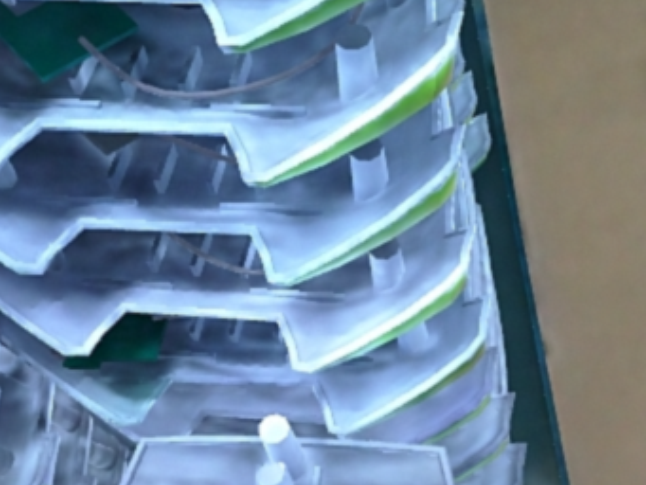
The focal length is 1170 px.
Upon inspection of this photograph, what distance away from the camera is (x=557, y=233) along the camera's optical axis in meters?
0.379

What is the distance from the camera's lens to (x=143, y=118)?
0.195m

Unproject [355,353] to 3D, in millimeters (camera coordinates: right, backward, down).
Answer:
(6, -215, 20)

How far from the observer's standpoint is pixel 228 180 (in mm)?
225

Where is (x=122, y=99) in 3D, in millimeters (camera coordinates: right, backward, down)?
(-34, -205, -24)

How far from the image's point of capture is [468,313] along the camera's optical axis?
0.775 ft

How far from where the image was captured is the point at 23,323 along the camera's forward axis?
22.7 centimetres

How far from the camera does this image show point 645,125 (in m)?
0.386

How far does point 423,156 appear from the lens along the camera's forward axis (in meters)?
0.205

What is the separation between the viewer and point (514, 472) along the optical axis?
290 millimetres

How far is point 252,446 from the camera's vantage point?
0.777ft

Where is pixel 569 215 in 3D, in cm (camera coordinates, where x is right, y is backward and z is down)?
(8.0, -38.1, -0.9)

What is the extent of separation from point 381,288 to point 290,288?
0.064 ft
